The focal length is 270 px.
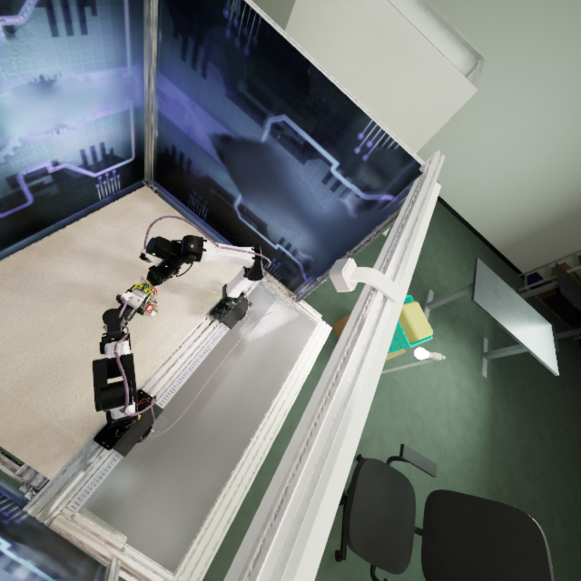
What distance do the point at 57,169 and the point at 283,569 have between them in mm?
1370

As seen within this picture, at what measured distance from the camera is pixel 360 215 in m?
1.03

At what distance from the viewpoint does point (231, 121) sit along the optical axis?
3.373 feet

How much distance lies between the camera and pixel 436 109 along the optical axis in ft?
4.99

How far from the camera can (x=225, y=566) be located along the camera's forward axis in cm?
150.4

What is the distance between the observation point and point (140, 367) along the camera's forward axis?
1.07m

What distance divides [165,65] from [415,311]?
2013 mm

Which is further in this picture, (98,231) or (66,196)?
(98,231)

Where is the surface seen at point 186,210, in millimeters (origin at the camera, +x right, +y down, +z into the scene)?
(-595, -460, 1530)

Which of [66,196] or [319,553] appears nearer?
[319,553]

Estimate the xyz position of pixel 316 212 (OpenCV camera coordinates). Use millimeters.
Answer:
(109, -326, 1122)

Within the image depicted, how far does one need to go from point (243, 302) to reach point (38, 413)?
85.0cm

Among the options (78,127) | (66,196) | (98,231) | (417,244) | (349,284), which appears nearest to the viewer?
(349,284)

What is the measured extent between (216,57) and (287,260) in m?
0.84

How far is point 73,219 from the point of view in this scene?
4.073 ft

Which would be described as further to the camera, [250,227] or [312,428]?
[250,227]

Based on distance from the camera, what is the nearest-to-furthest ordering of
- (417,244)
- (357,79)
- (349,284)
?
(349,284) < (417,244) < (357,79)

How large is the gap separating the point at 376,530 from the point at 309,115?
2.04 m

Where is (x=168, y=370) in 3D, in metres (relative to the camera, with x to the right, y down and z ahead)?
(-0.513, 0.337, 1.122)

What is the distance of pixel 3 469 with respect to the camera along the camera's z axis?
840mm

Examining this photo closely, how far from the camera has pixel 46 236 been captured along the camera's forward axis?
3.841 ft

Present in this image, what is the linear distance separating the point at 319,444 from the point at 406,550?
1.92m

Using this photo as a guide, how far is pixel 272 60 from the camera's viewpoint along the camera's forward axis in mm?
828
